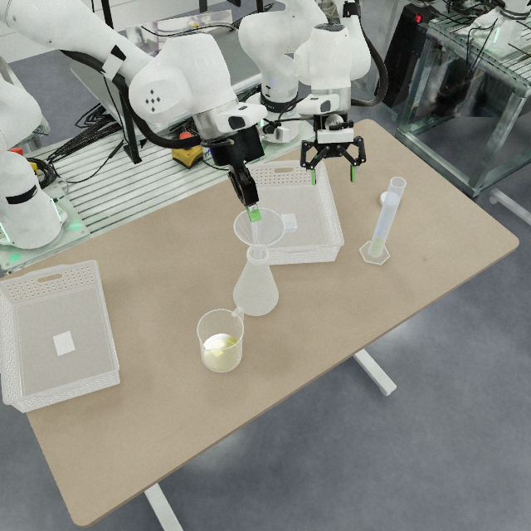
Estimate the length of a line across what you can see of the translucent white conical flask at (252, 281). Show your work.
Physical size: about 7.9 cm
Edge pixels: (238, 281), (274, 281)
Size in the image = 274 - 238 = 36 px
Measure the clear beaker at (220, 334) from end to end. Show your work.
Physical size: about 13.5 cm
Edge pixels: (220, 308), (220, 372)
Size in the image = 372 - 308 = 64 px
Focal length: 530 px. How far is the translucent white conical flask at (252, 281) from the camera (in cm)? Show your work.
Distance from the camera = focal length * physical size / size in the image = 530 * 7.9 / 36 = 116.3 cm
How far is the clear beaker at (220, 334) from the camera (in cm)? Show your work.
Distance from the camera = focal length * physical size / size in the image = 530 * 13.5 / 64 = 111.8 cm
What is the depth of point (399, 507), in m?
1.79
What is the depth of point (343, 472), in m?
1.85
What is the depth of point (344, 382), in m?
2.06
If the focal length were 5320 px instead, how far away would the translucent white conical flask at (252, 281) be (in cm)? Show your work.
Distance from the camera = focal length * physical size / size in the image = 5320 * 7.9 / 36 = 1167.4 cm
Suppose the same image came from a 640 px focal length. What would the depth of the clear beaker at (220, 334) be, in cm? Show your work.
Distance from the camera = focal length * physical size / size in the image = 640 * 13.5 / 64 = 135.0 cm
